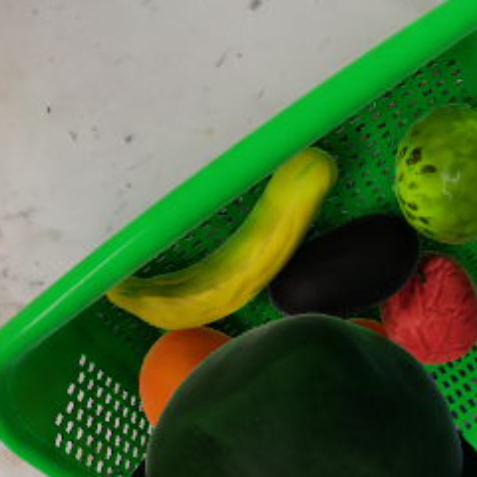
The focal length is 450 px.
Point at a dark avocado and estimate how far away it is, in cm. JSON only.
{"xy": [326, 273], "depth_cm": 23.1}
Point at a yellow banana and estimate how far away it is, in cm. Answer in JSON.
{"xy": [181, 301], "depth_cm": 23.6}
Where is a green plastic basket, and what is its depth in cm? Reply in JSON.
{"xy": [36, 368], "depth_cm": 20.5}
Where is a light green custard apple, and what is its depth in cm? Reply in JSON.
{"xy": [454, 195], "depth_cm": 20.8}
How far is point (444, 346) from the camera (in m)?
0.248
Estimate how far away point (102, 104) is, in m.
0.224
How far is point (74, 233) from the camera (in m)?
0.245
